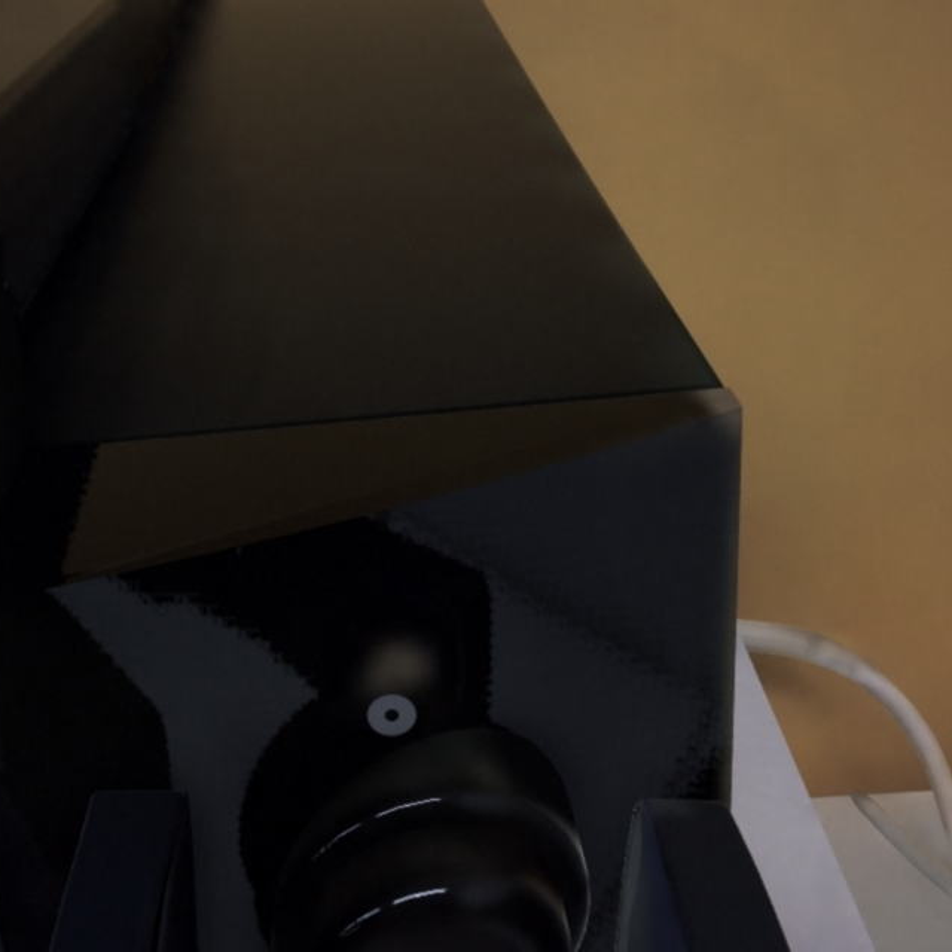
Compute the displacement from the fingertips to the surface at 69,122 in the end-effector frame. 39 millimetres left, then 38 millimetres up, then 94 millimetres forward
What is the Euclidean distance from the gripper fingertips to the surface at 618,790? approximately 27 millimetres
